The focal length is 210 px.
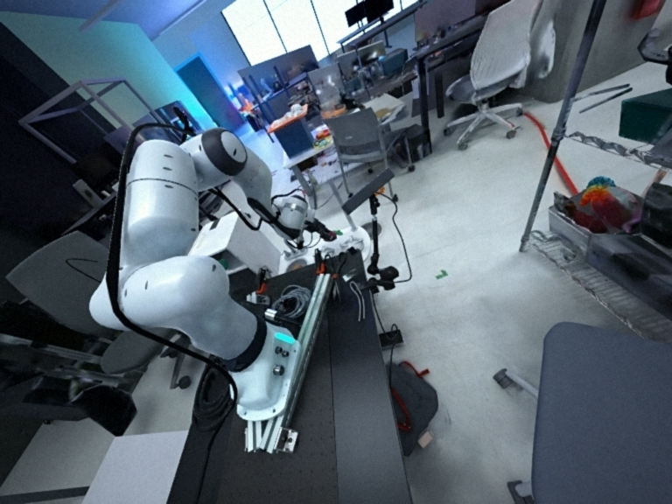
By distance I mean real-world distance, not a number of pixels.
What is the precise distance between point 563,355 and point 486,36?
2048 mm

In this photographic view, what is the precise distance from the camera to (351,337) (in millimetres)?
606

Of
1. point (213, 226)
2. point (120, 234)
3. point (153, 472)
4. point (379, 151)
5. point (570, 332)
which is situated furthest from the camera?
point (379, 151)

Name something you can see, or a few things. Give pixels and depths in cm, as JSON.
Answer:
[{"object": "coiled gray cable", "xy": [301, 294], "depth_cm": 73.7}, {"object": "light gray office chair", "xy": [508, 53], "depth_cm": 162.1}, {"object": "blue box", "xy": [290, 135], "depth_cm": 195.3}]

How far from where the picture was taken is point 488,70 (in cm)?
167.1

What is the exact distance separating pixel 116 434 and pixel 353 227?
194.1 centimetres

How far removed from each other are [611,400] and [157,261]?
1017mm

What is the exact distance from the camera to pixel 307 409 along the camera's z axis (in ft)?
1.740

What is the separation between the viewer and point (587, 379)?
0.528 m

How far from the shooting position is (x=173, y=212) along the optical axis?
37.9 centimetres

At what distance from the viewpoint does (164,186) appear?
0.379 m

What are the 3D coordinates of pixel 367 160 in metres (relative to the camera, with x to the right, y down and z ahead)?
(0.269, -0.771, 1.813)

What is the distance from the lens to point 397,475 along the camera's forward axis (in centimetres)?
40.3

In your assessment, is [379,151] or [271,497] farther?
[379,151]

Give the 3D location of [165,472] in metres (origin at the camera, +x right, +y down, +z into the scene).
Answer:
(-0.503, 0.650, 0.635)

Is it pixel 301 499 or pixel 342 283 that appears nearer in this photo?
pixel 301 499

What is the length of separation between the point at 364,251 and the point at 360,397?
721 millimetres

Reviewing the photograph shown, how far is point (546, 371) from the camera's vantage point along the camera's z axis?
1.877 feet
